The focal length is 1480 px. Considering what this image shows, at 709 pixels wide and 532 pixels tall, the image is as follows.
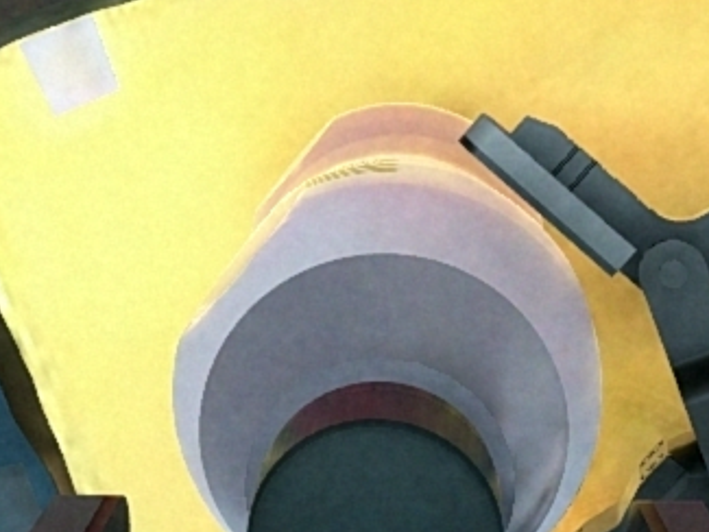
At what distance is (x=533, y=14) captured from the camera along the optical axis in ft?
1.19

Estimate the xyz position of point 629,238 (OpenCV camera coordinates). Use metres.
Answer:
(0.050, -0.005, 0.266)

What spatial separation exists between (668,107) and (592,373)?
16.6cm

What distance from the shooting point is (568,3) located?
361 mm

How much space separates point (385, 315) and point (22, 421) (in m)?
0.21

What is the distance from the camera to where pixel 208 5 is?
1.191 feet

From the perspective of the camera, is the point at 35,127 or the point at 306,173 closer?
the point at 306,173

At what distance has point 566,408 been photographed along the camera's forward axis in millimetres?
205

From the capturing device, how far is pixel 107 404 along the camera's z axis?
0.38 m

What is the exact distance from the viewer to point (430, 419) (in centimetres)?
16.9

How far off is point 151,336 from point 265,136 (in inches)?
2.33

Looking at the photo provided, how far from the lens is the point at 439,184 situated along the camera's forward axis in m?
0.22

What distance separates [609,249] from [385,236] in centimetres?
7.2

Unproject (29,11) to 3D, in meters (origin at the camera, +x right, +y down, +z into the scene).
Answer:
(-0.080, -0.063, 0.366)

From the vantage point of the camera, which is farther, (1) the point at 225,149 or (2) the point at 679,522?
(1) the point at 225,149

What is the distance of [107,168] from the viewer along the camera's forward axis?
1.218 ft

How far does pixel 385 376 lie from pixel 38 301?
0.703 feet

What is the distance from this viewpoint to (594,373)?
0.22m

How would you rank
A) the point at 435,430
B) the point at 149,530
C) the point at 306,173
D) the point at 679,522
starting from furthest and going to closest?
the point at 149,530 > the point at 306,173 > the point at 435,430 > the point at 679,522

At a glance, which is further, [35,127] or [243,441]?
[35,127]

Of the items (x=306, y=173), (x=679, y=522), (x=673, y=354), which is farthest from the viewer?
(x=306, y=173)

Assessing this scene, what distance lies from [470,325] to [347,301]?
0.02m

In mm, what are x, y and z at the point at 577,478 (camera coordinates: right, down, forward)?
(32, 31, 214)
